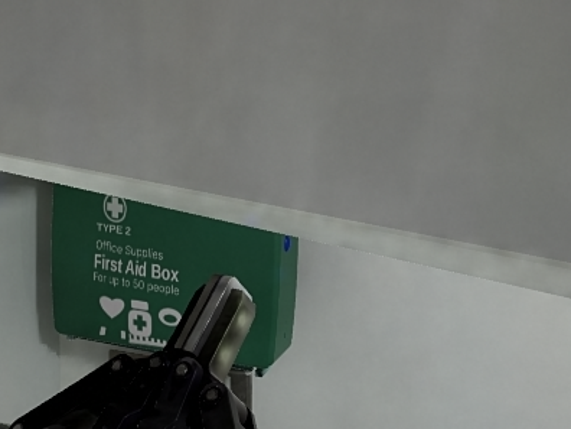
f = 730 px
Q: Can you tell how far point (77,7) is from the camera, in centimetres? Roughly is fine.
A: Approximately 26 cm.
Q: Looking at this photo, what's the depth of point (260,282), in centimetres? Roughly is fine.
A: Approximately 97 cm.
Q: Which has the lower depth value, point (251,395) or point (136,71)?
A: Point (136,71).
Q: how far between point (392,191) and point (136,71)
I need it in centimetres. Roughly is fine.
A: Approximately 11 cm.
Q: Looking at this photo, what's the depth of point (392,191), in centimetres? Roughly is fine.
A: Approximately 18 cm.
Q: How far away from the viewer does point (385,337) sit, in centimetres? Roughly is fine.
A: Approximately 103 cm.
